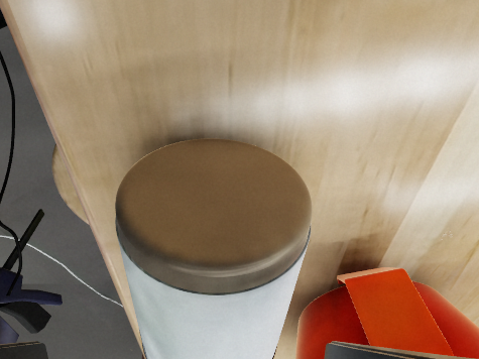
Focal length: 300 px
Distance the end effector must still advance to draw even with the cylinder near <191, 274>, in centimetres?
0.5 centimetres
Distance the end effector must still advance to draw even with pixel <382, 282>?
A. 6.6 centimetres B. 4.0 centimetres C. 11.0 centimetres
A. 6.6 centimetres
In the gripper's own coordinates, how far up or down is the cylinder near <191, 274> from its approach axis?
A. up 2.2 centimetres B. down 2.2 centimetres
A. up 2.2 centimetres
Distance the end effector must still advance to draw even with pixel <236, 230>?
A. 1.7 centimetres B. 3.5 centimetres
A. 1.7 centimetres
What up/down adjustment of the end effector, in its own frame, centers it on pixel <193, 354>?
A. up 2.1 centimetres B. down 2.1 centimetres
B. down 2.1 centimetres
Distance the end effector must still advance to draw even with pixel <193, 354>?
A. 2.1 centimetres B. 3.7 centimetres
A. 2.1 centimetres
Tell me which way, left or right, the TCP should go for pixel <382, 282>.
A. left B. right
B. right
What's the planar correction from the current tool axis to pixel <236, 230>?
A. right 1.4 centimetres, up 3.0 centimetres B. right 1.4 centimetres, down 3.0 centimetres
A. right 1.4 centimetres, up 3.0 centimetres
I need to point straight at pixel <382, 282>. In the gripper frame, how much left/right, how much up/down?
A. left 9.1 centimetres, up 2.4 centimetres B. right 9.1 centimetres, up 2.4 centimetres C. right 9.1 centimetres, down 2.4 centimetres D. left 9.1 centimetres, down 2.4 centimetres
C. right 9.1 centimetres, down 2.4 centimetres
